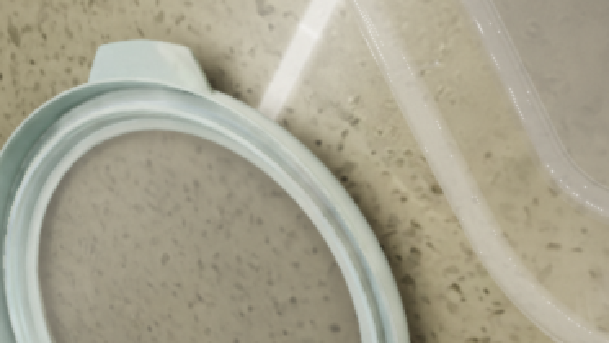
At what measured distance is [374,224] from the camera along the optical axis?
0.16 meters

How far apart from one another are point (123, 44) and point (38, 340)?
5.71 inches

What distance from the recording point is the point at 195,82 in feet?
0.54

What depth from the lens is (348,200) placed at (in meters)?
0.15

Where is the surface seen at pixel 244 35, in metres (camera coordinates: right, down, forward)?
(-0.018, -0.044, 0.167)

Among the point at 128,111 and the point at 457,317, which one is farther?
the point at 128,111

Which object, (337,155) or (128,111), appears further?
(128,111)

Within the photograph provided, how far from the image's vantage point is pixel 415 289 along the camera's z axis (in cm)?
15.4

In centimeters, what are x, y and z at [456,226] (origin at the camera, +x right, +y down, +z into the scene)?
(4.6, 1.6, 14.4)

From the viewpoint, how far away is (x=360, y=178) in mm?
157

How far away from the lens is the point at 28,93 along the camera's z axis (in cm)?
21.9

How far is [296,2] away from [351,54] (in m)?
0.02

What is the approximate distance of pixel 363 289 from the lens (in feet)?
0.49

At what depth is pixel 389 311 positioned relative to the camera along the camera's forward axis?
5.58 inches

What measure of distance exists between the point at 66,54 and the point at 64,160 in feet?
0.13

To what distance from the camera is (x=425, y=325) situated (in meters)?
0.15

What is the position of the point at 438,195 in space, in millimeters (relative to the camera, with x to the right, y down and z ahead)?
(41, 7, 145)

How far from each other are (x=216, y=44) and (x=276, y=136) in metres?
0.04

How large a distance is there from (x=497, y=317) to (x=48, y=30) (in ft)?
0.63

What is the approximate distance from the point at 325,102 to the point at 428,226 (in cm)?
5.0

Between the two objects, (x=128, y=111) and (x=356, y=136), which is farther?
(x=128, y=111)
